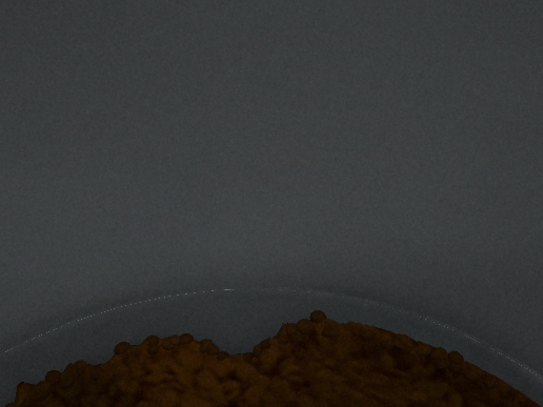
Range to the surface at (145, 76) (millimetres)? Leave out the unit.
318

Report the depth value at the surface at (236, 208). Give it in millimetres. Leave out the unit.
263

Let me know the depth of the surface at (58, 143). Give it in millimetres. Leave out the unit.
289

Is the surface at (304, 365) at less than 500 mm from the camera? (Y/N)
Y.

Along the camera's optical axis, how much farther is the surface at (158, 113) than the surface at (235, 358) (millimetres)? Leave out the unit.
96

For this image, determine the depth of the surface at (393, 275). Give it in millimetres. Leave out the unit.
242

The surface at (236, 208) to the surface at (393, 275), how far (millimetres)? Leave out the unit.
53

